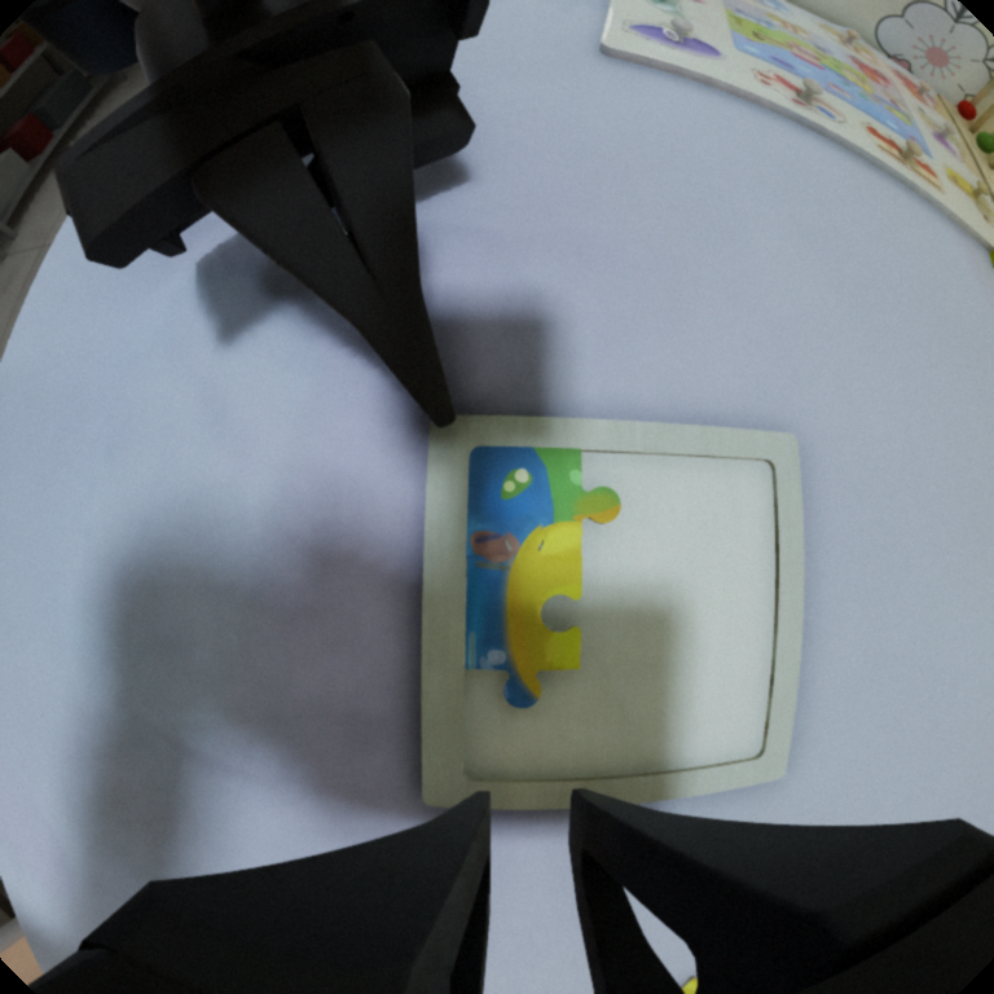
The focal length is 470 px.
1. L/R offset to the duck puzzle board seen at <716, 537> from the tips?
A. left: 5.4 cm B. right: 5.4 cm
B
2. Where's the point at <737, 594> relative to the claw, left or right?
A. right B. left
A
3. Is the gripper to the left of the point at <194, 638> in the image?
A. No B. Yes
A
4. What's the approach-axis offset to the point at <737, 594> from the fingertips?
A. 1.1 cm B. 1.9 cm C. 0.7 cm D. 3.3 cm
D
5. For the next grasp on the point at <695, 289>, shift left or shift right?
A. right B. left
A
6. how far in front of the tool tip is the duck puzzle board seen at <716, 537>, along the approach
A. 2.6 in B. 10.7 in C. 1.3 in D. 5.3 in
C
